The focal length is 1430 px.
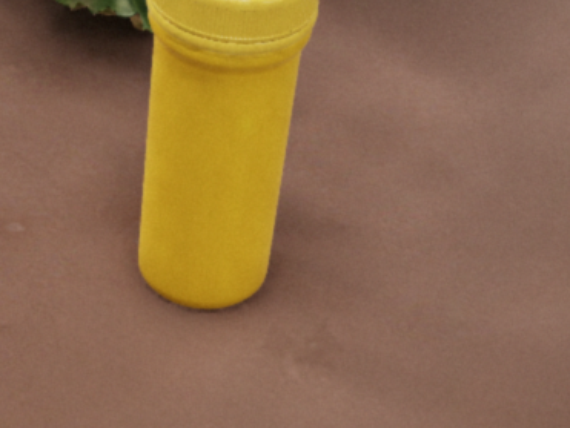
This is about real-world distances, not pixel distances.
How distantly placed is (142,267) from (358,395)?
11.2cm

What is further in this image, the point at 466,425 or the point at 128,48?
the point at 128,48

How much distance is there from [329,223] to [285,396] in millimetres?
114

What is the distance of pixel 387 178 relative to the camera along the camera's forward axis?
711 millimetres

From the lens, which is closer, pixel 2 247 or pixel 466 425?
pixel 466 425

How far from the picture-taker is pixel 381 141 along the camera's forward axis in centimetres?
73.4

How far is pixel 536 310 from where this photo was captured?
2.138 ft

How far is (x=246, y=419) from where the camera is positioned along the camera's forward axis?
0.581 metres

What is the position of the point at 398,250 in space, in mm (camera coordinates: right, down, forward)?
(53, 17, 671)

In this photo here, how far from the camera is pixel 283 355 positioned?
0.611 metres

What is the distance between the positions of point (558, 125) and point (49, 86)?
0.267 m

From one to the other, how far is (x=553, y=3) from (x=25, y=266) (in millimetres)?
383

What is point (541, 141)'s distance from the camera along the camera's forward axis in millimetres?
750

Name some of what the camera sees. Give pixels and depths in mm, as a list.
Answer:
- yellow sauce bottle [240, 154]: 569 mm

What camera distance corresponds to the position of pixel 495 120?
760 mm

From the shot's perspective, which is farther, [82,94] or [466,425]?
[82,94]

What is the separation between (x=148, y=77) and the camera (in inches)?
29.61

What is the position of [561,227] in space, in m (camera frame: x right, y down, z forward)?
(0.133, 0.007, 0.699)
